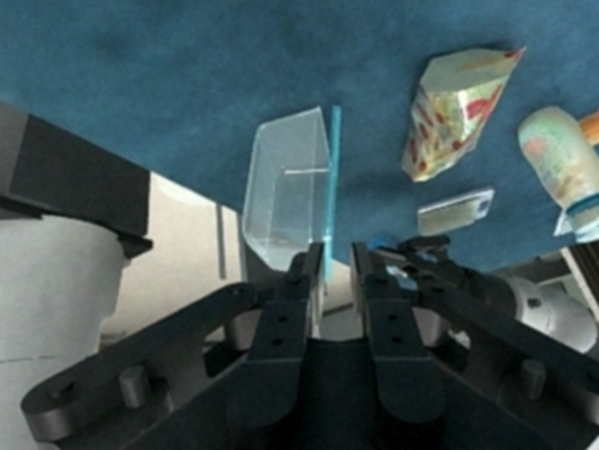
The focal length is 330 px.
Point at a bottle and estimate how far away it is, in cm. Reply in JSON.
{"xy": [582, 167], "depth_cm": 32.6}
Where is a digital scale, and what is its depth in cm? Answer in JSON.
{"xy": [447, 219], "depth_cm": 55.1}
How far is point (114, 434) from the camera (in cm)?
6.6
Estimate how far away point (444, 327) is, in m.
0.109
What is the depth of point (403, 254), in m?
0.333
